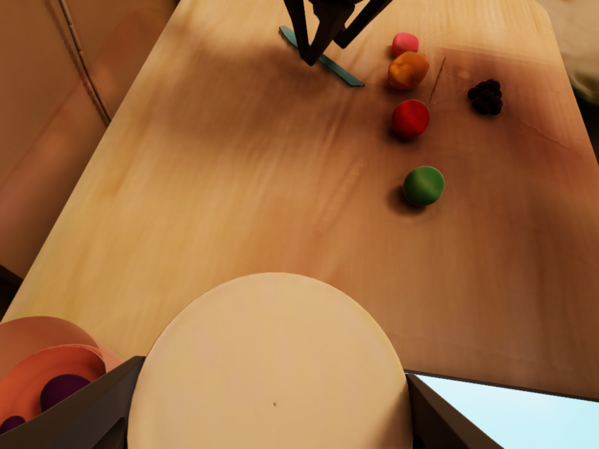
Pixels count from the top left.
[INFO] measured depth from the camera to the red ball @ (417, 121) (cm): 28.4
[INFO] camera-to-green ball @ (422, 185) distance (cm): 25.3
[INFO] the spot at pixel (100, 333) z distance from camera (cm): 21.2
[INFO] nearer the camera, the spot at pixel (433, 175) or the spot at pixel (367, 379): spot at pixel (367, 379)
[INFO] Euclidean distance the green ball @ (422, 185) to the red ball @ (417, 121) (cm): 6.2
